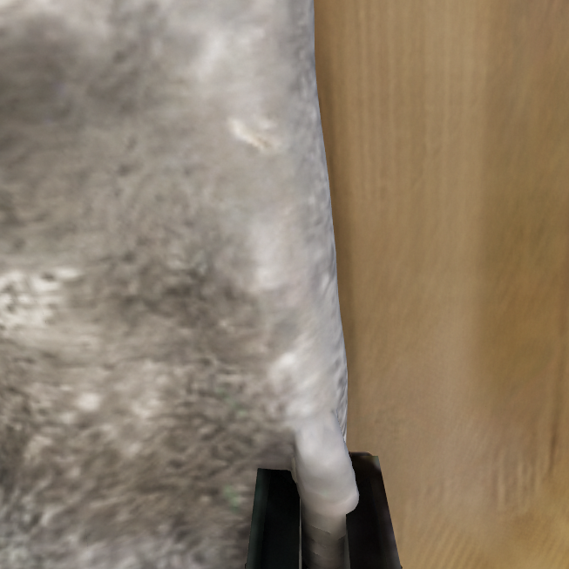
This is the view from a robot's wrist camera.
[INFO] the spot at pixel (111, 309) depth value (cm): 9
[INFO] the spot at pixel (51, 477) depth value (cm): 10
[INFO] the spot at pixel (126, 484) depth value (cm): 11
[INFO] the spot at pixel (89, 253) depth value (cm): 9
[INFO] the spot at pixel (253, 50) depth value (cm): 7
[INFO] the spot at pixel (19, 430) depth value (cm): 10
